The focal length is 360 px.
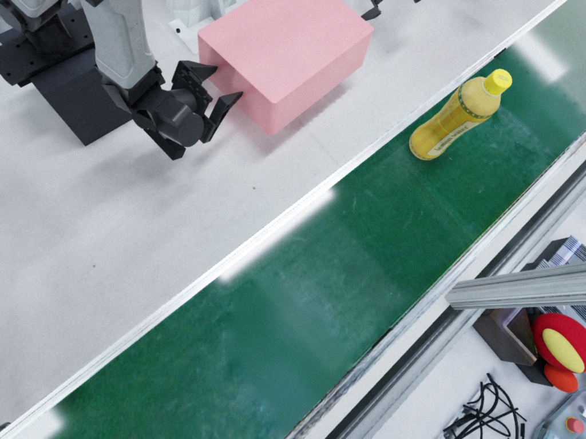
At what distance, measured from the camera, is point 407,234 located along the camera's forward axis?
0.665 m

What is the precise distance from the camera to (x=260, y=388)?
55.6cm

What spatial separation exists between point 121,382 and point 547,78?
1051 millimetres

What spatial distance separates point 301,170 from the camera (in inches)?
34.72

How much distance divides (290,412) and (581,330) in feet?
2.321

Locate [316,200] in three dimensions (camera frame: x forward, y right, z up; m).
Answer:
(0.651, 0.043, 0.035)

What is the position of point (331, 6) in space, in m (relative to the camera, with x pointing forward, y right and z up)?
(0.785, 0.084, 0.465)

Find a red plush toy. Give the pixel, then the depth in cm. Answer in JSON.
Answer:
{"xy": [563, 359], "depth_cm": 80.2}

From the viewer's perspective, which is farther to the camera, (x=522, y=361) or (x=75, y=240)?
(x=522, y=361)

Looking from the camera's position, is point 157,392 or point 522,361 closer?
point 157,392

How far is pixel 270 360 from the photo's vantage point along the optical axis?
0.569 meters

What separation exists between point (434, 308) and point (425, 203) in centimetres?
30.3

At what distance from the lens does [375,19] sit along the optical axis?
1042 millimetres

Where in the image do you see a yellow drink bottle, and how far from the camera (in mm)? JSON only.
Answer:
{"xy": [455, 115], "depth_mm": 571}

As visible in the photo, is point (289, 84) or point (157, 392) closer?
point (157, 392)

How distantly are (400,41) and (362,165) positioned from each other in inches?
22.48

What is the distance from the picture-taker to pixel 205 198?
2.699 feet

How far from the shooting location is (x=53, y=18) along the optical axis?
0.575 m

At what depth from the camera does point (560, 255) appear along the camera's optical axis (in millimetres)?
976
